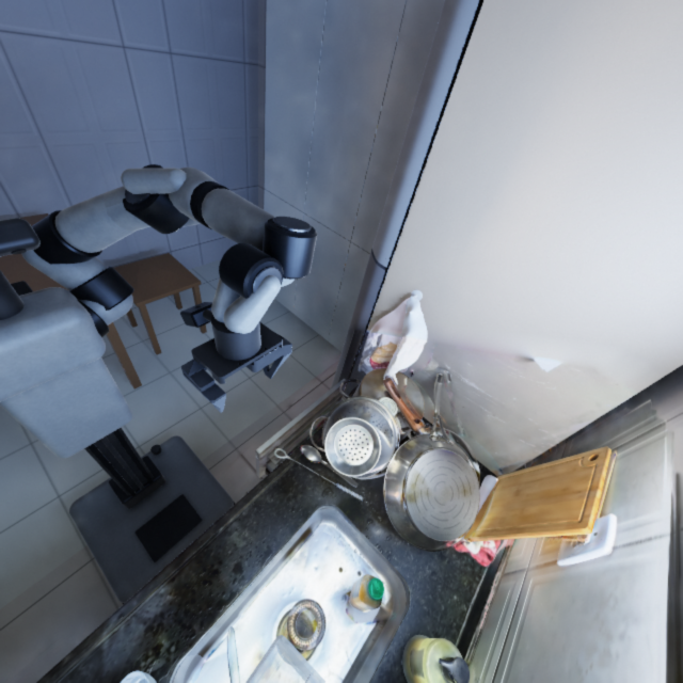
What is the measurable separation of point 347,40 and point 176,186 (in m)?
1.417

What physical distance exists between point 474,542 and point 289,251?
84.3 centimetres

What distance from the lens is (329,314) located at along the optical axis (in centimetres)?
224.1

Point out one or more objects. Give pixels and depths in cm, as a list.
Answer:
- steel frying pan [429, 498]: 74.3 cm
- steel colander [353, 433]: 74.7 cm
- sink drain strainer [301, 626]: 71.0 cm
- wooden cutting board [517, 509]: 71.9 cm

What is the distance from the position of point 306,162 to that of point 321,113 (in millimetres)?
260

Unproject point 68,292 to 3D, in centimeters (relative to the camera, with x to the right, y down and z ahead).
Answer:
(-51.0, -9.1, 56.9)

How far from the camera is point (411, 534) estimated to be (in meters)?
0.733

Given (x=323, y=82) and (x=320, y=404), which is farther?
(x=323, y=82)

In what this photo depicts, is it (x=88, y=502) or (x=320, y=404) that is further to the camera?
(x=88, y=502)

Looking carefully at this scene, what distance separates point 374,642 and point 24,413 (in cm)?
89.3

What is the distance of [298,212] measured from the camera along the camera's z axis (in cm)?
198.0

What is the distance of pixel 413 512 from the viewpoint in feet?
2.380

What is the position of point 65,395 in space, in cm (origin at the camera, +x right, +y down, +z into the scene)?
(-57.0, 11.1, 62.8)

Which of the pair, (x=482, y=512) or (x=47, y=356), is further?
(x=482, y=512)

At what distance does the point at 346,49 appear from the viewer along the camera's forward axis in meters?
1.334

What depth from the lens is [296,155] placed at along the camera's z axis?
5.835 feet

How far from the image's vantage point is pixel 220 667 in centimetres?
64.4

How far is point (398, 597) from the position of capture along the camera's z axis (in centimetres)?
73.9
